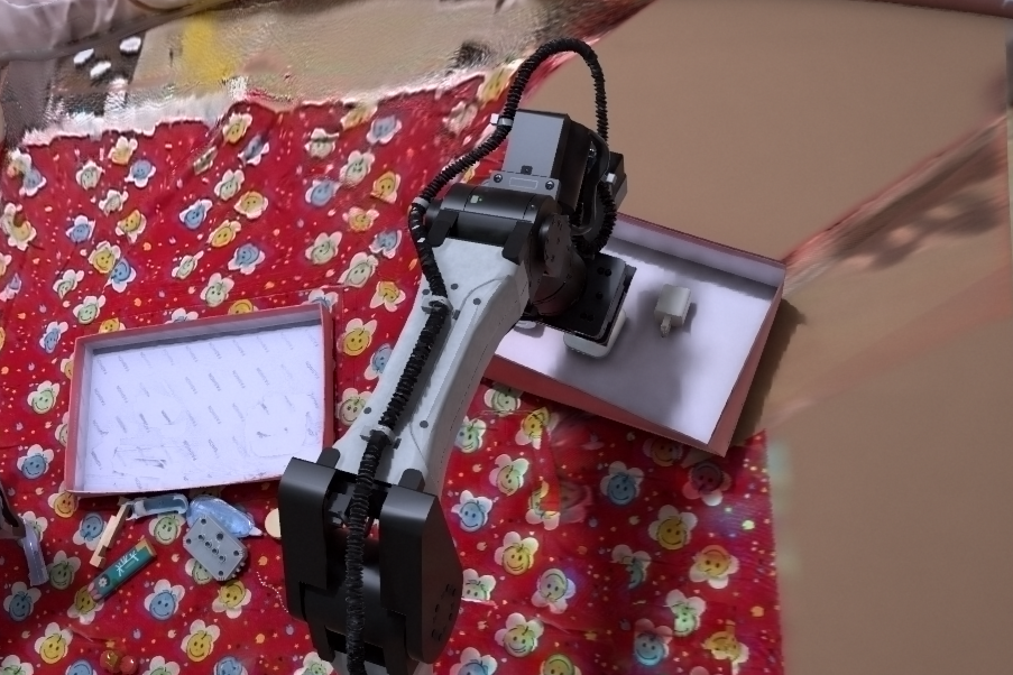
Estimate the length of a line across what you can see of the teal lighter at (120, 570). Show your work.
Actual span ≈ 8.2 cm
Endpoints: (89, 596), (152, 545)
Apparent span = √((152 − 89)² + (596 − 545)²) = 81 px
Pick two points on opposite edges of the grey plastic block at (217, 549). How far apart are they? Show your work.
Actual span ≈ 6.9 cm
Endpoints: (191, 523), (239, 571)
Apparent span = √((239 − 191)² + (571 − 523)²) = 68 px
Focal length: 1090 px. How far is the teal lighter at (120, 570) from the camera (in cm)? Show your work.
Distance from the camera = focal length × actual span ÷ apparent span = 1090 × 8.2 ÷ 81 = 110.3 cm
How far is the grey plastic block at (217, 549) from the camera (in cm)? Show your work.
Distance from the camera = focal length × actual span ÷ apparent span = 1090 × 6.9 ÷ 68 = 110.6 cm
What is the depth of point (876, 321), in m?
0.980
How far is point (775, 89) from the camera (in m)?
1.104
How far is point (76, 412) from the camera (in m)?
1.166
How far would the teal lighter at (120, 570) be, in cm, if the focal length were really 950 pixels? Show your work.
Distance from the camera = focal length × actual span ÷ apparent span = 950 × 8.2 ÷ 81 = 96.2 cm
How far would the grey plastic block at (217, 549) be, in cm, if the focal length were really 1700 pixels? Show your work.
Distance from the camera = focal length × actual span ÷ apparent span = 1700 × 6.9 ÷ 68 = 172.5 cm
